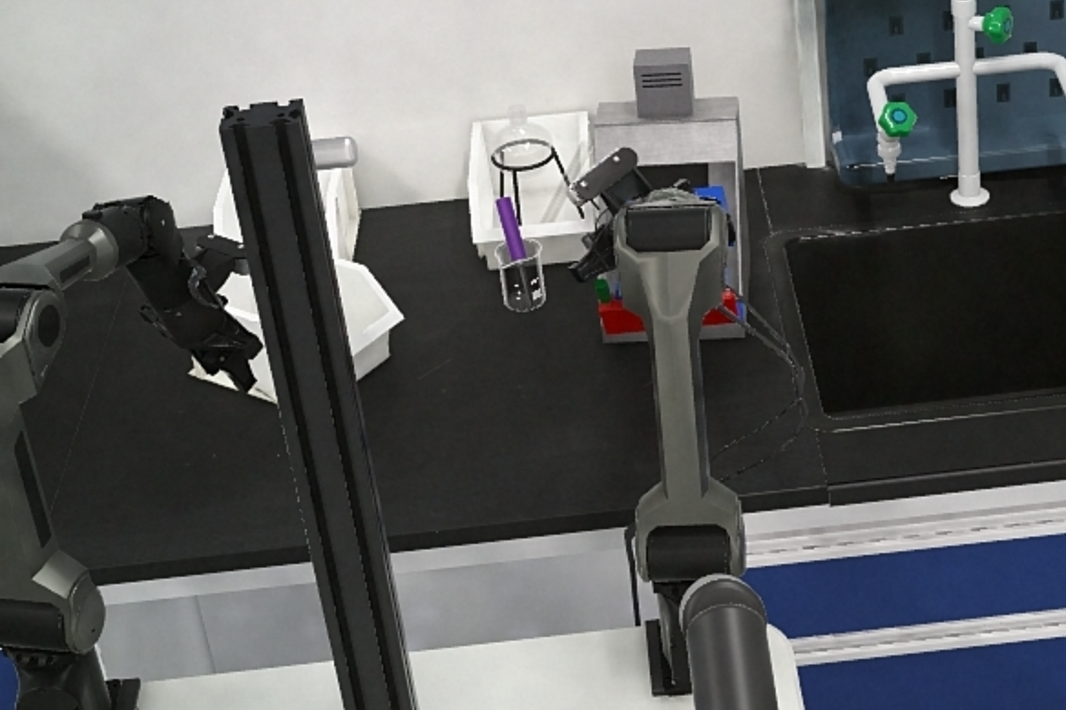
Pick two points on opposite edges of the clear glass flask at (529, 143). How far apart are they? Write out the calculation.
True size ≈ 6.6 cm
Edges: (502, 129), (549, 153)
Size in the image = sqrt((549 - 502)^2 + (153 - 129)^2) = 53 px
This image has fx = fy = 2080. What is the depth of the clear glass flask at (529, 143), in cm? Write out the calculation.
Distance = focal length * true size / size in the image = 2080 * 6.6 / 53 = 259.0 cm
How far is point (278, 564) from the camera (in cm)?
214.0
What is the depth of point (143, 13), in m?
2.60
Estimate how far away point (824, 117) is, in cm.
274.9
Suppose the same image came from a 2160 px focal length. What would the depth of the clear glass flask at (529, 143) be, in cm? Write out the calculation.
Distance = focal length * true size / size in the image = 2160 * 6.6 / 53 = 269.0 cm
